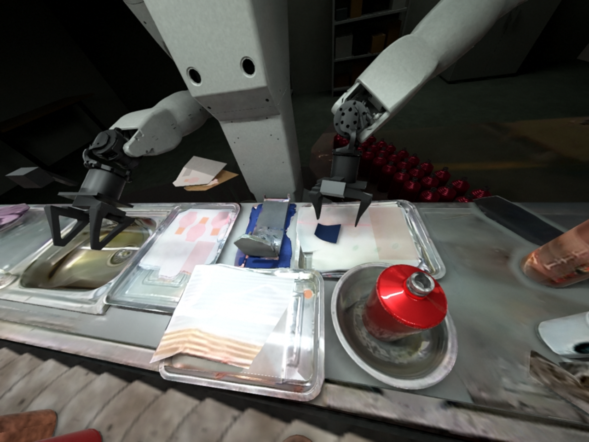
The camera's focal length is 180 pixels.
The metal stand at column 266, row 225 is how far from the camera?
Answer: 56.8 cm.
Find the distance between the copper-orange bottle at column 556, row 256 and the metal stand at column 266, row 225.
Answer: 63.0 cm.
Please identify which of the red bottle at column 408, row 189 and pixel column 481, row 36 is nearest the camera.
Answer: Pixel column 481, row 36.
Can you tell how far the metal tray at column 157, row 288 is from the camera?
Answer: 49.5 cm.
